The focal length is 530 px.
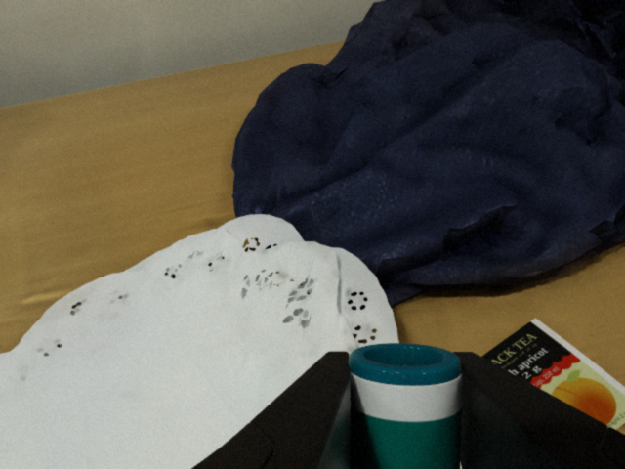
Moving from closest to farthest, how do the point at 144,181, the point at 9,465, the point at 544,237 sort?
the point at 9,465 < the point at 544,237 < the point at 144,181

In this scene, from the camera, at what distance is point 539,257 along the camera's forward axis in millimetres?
298

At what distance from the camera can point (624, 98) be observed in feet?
1.331

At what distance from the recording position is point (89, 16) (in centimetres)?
63.9

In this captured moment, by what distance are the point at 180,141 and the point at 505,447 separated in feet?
1.579

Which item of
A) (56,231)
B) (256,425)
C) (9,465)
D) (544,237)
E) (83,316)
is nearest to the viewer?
(256,425)

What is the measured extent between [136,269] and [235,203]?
82mm

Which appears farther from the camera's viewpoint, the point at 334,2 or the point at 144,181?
the point at 334,2

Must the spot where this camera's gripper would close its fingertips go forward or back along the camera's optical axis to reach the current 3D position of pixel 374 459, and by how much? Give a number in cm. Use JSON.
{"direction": "back", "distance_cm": 1.7}

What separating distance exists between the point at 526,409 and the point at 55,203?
46.5 centimetres

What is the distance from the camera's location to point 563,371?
10.18 inches

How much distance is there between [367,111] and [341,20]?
1.168ft

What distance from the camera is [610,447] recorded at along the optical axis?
6.0 cm

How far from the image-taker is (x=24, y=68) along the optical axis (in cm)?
67.0

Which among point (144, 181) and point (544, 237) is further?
point (144, 181)

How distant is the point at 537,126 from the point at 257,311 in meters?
0.205

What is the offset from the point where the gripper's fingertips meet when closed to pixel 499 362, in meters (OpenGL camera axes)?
(0.079, -0.037, -0.167)

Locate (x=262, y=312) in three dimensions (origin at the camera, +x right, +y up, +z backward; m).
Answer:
(-0.028, -0.044, -0.297)

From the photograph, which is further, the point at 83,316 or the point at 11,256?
the point at 11,256

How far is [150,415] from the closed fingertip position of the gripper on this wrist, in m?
0.206

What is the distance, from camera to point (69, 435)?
0.883 ft

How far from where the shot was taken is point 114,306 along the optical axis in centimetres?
33.8

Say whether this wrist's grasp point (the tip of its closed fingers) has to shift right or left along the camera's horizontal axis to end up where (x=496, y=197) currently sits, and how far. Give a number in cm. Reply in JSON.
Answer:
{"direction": "right", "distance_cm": 9.2}

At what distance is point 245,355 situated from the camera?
28.9 centimetres

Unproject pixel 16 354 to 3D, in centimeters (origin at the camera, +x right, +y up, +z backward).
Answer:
(-17.5, -7.1, -31.3)

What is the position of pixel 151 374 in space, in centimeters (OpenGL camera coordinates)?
(-8.8, -7.7, -29.1)

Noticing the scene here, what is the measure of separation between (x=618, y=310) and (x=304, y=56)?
462 millimetres
